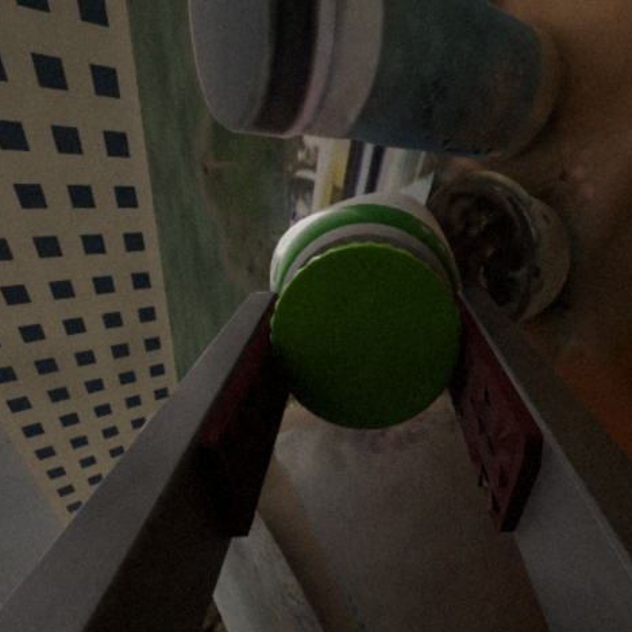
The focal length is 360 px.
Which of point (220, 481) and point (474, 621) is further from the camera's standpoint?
point (474, 621)

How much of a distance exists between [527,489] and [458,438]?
0.155 meters

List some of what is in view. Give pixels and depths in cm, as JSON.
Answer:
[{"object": "blue water bottle", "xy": [396, 64], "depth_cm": 12.3}]

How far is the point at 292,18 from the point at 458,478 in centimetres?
17.5

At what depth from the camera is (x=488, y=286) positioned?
15.9 centimetres

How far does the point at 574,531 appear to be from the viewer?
26 mm

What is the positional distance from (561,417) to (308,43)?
0.116 m

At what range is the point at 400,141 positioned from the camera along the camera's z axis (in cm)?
15.3

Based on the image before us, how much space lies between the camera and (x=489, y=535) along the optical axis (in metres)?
0.131

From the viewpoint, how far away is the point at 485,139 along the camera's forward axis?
0.541 ft

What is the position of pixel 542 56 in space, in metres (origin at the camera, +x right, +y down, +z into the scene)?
(0.102, -0.114, 0.155)

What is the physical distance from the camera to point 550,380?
3.9 cm

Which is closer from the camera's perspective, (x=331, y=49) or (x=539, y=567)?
(x=539, y=567)

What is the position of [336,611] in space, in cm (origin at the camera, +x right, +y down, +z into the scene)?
(0.7, 8.7, 9.6)

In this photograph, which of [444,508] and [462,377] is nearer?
[462,377]

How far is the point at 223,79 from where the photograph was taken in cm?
12.7

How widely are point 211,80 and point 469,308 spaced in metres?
0.124

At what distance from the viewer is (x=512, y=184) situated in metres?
0.151
